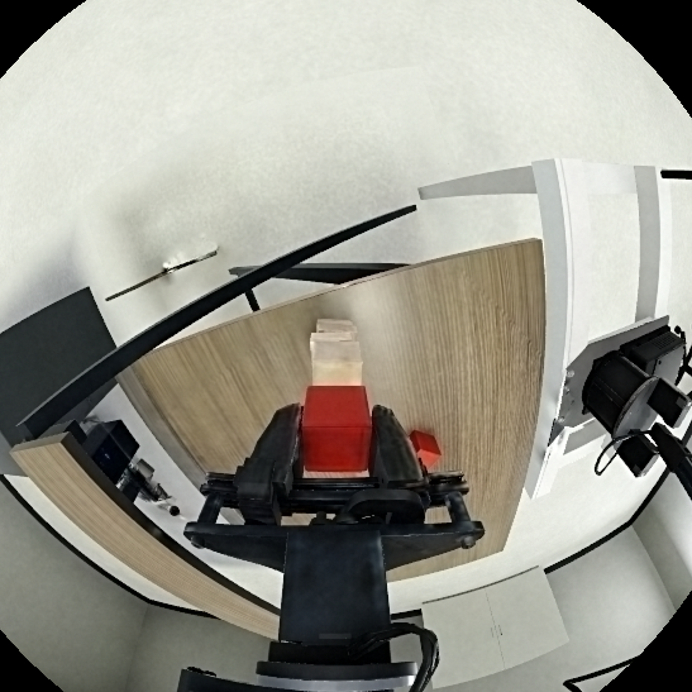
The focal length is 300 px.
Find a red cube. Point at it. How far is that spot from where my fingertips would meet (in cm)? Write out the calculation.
Where the fingertips would meet: pixel (336, 424), depth ≈ 13.9 cm
Red cube: pixel (338, 432), depth ≈ 11.8 cm
Forward = object depth - fingertip depth = 11.8 - 13.9 = -2.1 cm
Right of the fingertips ≈ 0.1 cm
Down from the fingertips ≈ -0.2 cm
Total distance = √(forward² + right² + down²) = √((-2.1)² + 0.1² + (-0.2)²) = 2.1 cm
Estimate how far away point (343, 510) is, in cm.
8.7
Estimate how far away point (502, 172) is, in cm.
34.4
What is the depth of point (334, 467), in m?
0.13
